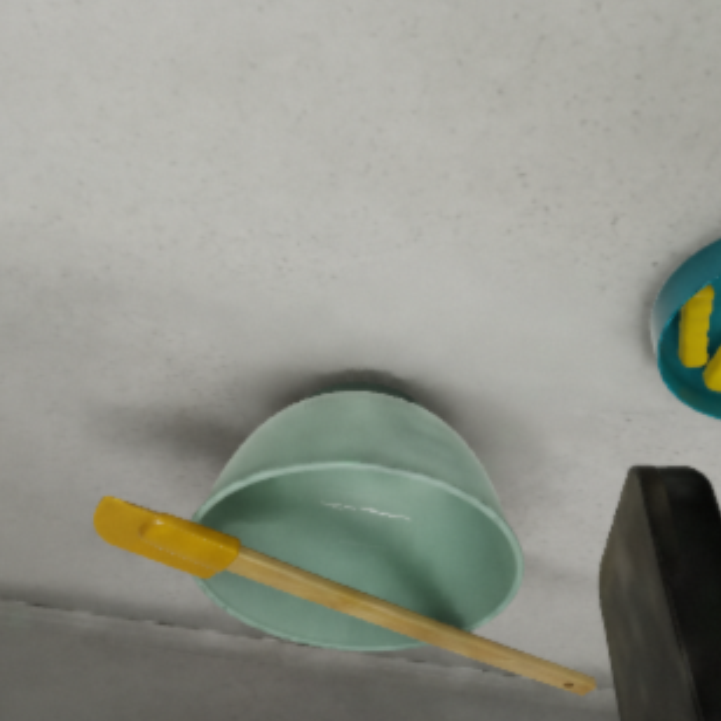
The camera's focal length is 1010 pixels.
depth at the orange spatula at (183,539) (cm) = 48.3
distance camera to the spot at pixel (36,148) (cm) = 43.8
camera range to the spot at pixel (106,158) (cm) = 44.0
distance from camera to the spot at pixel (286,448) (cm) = 46.9
